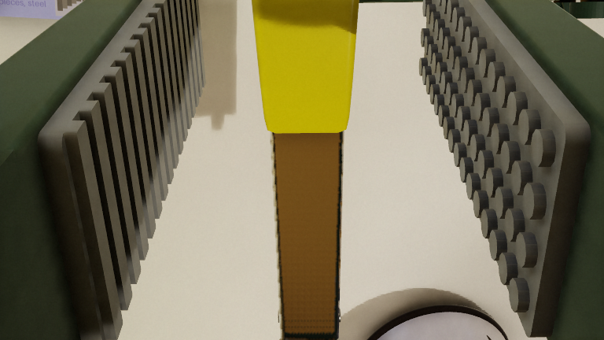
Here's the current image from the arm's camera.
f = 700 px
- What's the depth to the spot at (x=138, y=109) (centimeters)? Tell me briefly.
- Somewhere near 7.5 centimeters.
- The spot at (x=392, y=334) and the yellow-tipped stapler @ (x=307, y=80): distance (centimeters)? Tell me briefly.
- Roughly 21.5 centimeters in a straight line.
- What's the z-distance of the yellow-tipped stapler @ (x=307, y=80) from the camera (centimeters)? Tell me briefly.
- 13.3 centimeters from the camera.
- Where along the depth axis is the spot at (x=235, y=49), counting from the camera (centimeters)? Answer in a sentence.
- I'd say 25.8 centimeters.
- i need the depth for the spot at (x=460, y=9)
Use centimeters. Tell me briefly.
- Depth: 8.9 centimeters.
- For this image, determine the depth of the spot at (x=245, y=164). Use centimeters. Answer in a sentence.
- The camera is 28.1 centimeters from the spot at (x=245, y=164).
